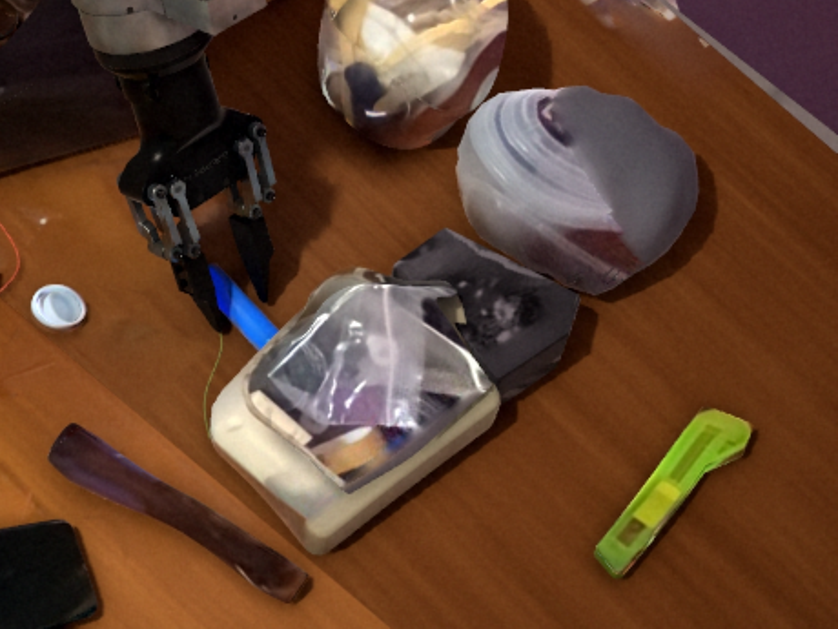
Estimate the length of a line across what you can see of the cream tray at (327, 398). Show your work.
Real size ≈ 12.8 cm
Endpoints: (317, 286), (463, 446)
Size in pixels = √((463 − 317)² + (446 − 286)²) = 217 px
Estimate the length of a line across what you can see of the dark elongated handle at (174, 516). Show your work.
Real size ≈ 16.2 cm
Endpoints: (54, 440), (297, 594)
Size in pixels = √((297 − 54)² + (594 − 440)²) = 288 px
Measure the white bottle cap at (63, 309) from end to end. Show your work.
Real size ≈ 3.3 cm
Endpoints: (31, 309), (85, 309)
Size in pixels = 85 − 31 = 54 px
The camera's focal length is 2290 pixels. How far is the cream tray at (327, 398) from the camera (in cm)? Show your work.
Distance from the camera = focal length × real size / size in pixels = 2290 × 12.8 / 217 = 135.1 cm
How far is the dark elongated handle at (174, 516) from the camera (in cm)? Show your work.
Distance from the camera = focal length × real size / size in pixels = 2290 × 16.2 / 288 = 128.8 cm
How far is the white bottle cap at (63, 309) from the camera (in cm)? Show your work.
Distance from the camera = focal length × real size / size in pixels = 2290 × 3.3 / 54 = 139.9 cm
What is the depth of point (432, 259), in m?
1.420
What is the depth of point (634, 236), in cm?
141.9
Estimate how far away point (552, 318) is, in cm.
139.4
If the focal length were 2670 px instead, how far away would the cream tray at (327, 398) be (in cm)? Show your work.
Distance from the camera = focal length × real size / size in pixels = 2670 × 12.8 / 217 = 157.5 cm
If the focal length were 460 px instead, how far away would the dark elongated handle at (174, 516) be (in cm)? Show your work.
Distance from the camera = focal length × real size / size in pixels = 460 × 16.2 / 288 = 25.9 cm
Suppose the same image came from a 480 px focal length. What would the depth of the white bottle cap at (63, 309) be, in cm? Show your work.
Distance from the camera = focal length × real size / size in pixels = 480 × 3.3 / 54 = 29.3 cm
